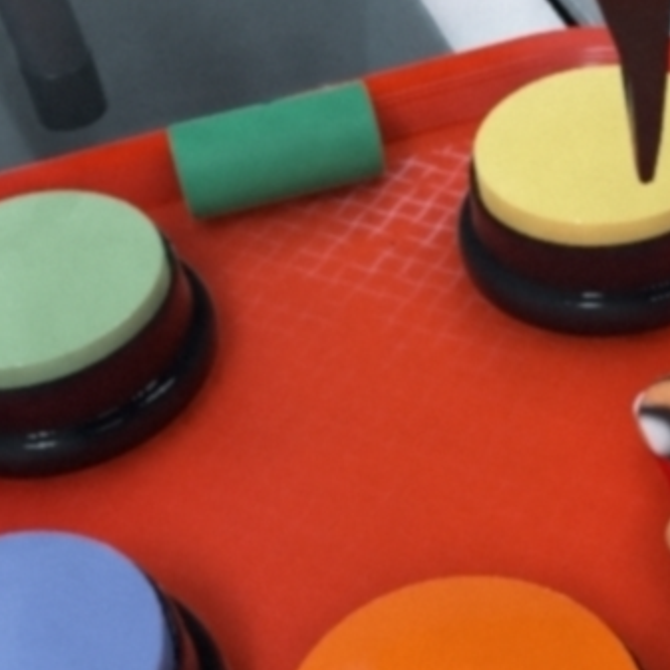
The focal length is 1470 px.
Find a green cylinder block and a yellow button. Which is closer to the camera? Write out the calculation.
Green cylinder block: at (253, 144), depth ≈ 42.9 cm
Yellow button: at (577, 249), depth ≈ 37.6 cm
Compare the depths: 37.6 < 42.9
Answer: yellow button
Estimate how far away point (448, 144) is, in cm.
46.2
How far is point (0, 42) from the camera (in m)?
0.580
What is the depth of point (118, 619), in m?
0.297
